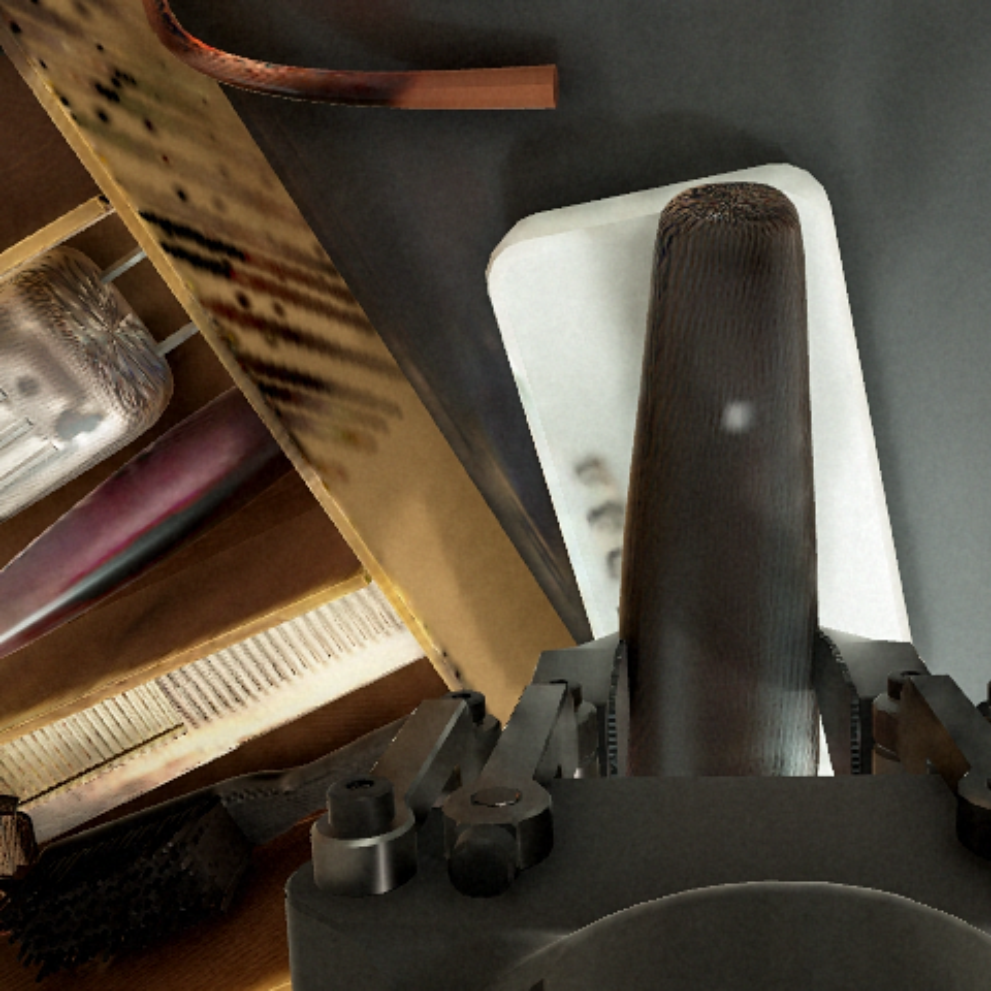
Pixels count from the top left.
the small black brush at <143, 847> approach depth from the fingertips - 2.4 inches.
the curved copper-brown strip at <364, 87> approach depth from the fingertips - 0.5 inches.
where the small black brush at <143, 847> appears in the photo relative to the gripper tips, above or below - Below.
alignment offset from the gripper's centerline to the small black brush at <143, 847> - Left by 5.5 inches, then down by 2.8 inches.
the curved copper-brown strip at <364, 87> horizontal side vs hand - Left.
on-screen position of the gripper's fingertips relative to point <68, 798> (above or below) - Above.
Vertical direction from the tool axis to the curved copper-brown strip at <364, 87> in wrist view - Up.
